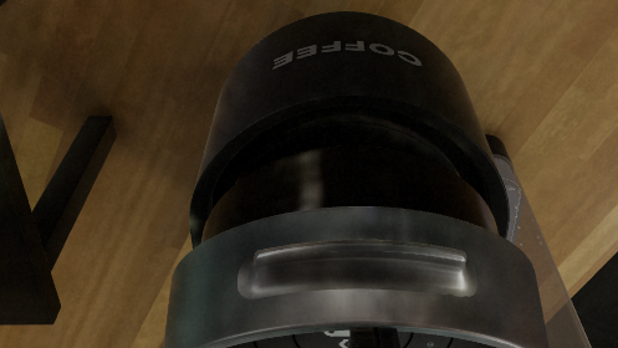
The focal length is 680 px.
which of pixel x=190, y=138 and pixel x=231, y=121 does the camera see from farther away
pixel x=190, y=138
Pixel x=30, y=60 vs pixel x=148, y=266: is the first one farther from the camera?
no
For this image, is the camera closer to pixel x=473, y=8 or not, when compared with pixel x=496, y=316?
no
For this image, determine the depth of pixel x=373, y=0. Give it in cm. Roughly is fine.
~49 centimetres
